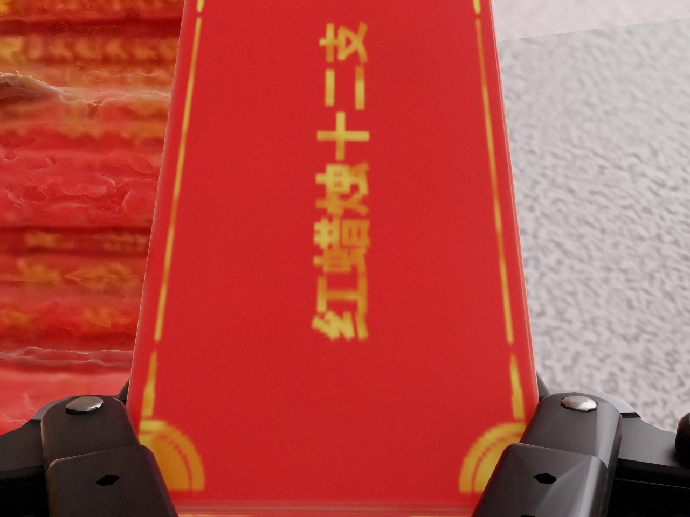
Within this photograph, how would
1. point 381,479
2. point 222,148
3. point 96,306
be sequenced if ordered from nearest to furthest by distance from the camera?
point 381,479 < point 222,148 < point 96,306

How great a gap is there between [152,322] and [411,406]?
0.043 metres

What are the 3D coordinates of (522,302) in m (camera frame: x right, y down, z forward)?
(0.029, 0.007, 0.126)

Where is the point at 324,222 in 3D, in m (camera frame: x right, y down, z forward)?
(-0.003, -0.006, 0.133)

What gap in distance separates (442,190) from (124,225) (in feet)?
1.797

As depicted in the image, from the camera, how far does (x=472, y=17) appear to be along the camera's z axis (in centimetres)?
15.6

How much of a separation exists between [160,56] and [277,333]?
751mm

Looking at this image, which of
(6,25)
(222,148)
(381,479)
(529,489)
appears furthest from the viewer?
(6,25)

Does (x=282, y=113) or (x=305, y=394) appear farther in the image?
(x=282, y=113)

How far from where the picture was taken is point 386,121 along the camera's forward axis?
0.469 feet

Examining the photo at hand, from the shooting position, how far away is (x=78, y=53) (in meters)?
0.822

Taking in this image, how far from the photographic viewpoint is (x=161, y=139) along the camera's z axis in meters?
0.691

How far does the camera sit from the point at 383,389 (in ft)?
0.389

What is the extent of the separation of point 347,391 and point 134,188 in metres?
0.565

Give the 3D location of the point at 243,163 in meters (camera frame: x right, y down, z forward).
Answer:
(-0.018, -0.017, 0.138)

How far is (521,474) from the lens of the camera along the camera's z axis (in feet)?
0.274

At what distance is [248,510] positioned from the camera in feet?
0.363

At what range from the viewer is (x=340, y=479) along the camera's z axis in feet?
0.368

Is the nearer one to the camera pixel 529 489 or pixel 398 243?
pixel 529 489

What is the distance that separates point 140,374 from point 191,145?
1.72 inches

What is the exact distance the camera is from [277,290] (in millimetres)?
127

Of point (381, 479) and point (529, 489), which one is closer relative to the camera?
point (529, 489)

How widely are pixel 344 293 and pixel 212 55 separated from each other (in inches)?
2.25
